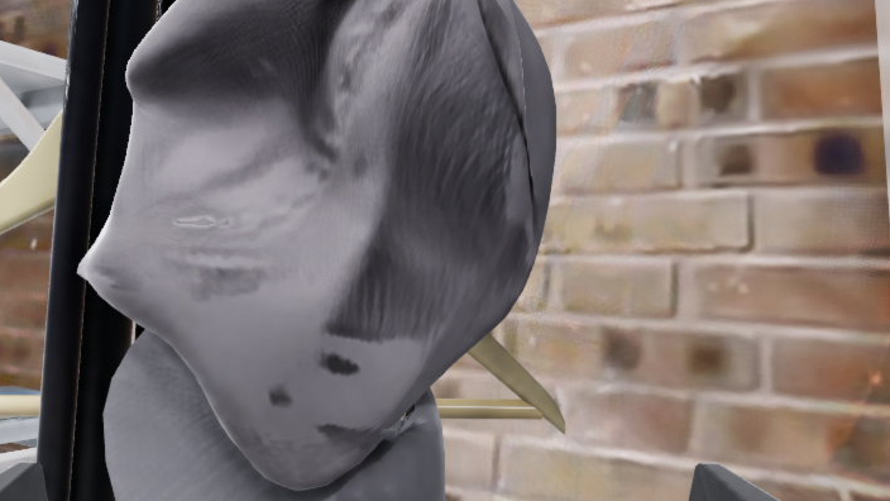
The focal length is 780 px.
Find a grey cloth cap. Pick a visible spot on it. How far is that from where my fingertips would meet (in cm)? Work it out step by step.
Where the fingertips would meet: pixel (366, 499), depth ≈ 10.8 cm
Grey cloth cap: pixel (304, 246), depth ≈ 20.6 cm
Forward = object depth − fingertip depth = 20.6 − 10.8 = 9.8 cm
Right of the fingertips ≈ -1.8 cm
Down from the fingertips ≈ -2.5 cm
Total distance = √(forward² + right² + down²) = √(9.8² + (-1.8)² + (-2.5)²) = 10.3 cm
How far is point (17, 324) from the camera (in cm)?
121.5
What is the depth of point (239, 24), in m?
0.210
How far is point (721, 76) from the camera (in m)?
0.713
